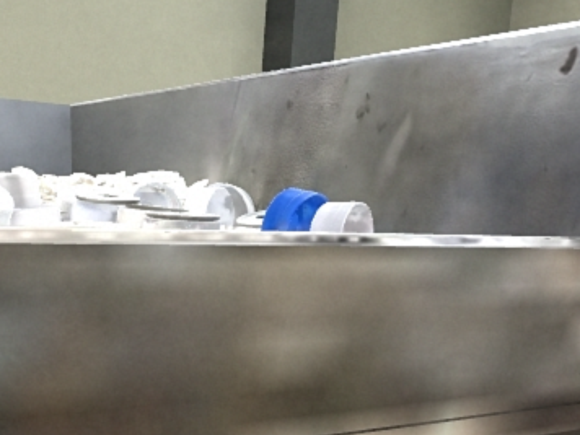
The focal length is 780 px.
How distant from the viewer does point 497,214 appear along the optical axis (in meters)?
0.579

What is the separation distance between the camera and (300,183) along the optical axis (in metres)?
0.775

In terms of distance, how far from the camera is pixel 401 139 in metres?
0.659

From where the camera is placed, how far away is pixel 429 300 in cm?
21.2

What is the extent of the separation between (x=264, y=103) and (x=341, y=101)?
126 mm

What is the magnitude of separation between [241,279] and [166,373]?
0.027 m

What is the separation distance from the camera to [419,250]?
0.206 meters

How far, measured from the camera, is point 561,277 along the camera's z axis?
240mm

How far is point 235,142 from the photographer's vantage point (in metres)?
0.875

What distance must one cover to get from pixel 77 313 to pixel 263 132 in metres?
0.682

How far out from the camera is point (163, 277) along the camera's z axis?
16.6cm

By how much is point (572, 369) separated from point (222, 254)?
0.447ft

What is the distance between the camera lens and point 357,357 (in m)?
0.201

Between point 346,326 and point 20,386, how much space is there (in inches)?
3.27

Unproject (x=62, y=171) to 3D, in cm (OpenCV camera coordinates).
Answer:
(-38.8, -7.9, 131.8)

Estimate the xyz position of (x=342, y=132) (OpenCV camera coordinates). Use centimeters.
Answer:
(4.6, -7.4, 72.1)

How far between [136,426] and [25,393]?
28mm

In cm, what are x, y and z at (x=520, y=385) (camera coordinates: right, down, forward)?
(6.9, 5.1, 24.0)
